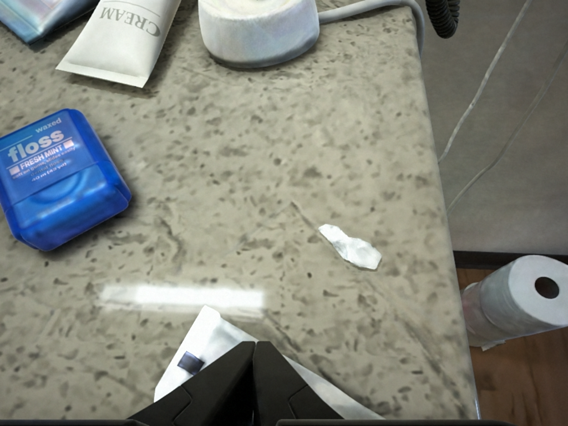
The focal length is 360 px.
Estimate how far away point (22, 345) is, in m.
0.125
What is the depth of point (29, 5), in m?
0.194
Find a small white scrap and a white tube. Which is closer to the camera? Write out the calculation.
Small white scrap: at (361, 252), depth: about 13.7 cm
White tube: at (124, 30), depth: about 17.2 cm
Compare the depths: 13.7 < 17.2
Closer: small white scrap
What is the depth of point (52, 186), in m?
0.134
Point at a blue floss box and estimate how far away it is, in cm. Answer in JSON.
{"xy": [45, 183], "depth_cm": 13.4}
